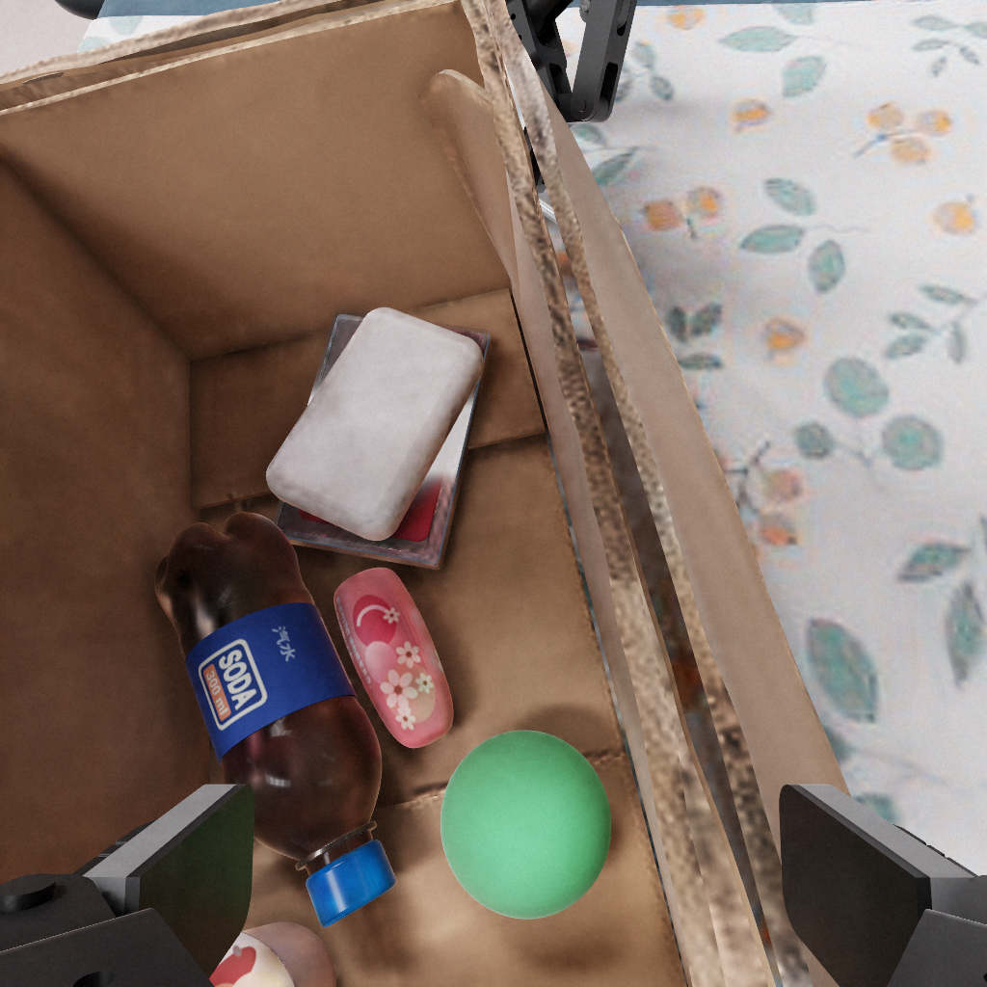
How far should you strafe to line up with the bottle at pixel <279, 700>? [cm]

8.3 left

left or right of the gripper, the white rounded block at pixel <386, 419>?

left

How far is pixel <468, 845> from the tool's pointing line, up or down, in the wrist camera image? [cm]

4.8 down

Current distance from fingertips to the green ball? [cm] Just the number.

12.6

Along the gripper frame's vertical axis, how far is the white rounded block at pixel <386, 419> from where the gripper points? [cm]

11.3 up

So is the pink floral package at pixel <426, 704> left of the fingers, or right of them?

left

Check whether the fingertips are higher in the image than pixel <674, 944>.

yes

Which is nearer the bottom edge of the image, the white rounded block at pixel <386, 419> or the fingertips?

the fingertips

